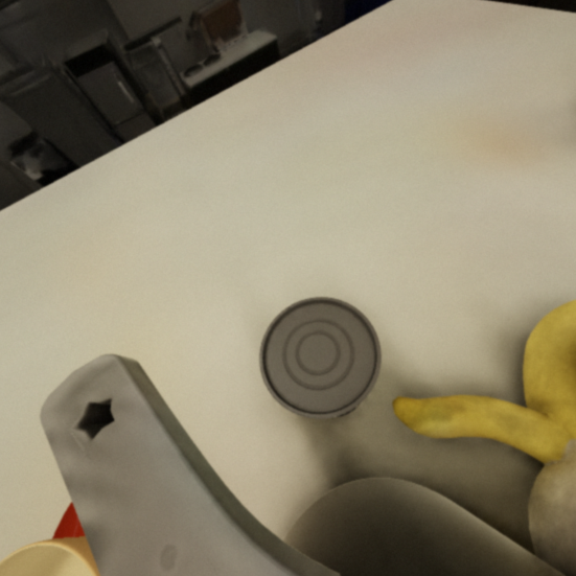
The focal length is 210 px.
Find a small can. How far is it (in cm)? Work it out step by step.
Pixel: (313, 362)
Edge pixels: (259, 358), (381, 358)
Size in pixels = 381 - 259 = 122 px
Actual size ≈ 4.3 cm
Distance from the camera = focal length × actual size / size in pixels = 210 × 4.3 / 122 = 7.4 cm
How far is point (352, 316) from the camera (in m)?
0.080
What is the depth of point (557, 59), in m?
0.209
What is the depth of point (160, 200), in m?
0.249
